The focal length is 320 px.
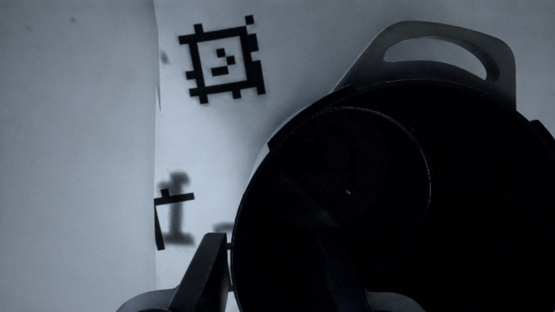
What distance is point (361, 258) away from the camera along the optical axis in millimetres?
183

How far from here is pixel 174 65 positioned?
0.162m

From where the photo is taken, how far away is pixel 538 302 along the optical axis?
4.39 inches

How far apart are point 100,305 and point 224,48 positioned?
0.539 feet

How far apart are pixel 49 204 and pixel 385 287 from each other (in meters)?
0.189

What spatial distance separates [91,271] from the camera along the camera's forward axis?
182 millimetres

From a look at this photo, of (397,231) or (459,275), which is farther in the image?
(397,231)

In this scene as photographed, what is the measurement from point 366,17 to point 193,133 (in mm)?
108

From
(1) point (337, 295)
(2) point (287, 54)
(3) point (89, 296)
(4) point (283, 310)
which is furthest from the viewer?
(3) point (89, 296)

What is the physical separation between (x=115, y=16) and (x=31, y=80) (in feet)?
0.181

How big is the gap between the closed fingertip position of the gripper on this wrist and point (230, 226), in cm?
8.1

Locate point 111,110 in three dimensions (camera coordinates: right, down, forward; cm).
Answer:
(-8.8, -2.4, 16.7)

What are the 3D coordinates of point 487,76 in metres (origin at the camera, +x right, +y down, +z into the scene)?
(0.070, -0.026, 0.105)

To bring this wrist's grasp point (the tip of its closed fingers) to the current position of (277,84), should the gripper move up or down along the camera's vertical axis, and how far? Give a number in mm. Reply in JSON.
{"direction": "up", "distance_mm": 71}

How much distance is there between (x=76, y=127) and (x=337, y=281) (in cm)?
16.0

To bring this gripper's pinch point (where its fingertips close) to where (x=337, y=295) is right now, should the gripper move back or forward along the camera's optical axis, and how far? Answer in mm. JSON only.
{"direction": "back", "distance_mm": 34}

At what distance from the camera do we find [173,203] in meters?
0.174

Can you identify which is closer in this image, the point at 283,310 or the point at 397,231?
the point at 283,310

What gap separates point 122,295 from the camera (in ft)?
0.606

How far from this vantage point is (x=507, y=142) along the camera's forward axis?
0.367 ft

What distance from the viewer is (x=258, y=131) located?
17.0 cm

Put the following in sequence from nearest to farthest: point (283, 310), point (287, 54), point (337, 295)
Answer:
point (337, 295) < point (283, 310) < point (287, 54)

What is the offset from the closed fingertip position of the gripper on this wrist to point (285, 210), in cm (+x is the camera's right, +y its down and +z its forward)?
(0.6, -0.4, 7.5)

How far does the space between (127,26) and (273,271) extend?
0.144 meters

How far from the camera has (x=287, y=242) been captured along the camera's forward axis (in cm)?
17.9

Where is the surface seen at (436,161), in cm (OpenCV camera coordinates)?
(8.6, 0.3, 17.1)

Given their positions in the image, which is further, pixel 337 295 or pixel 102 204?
pixel 102 204
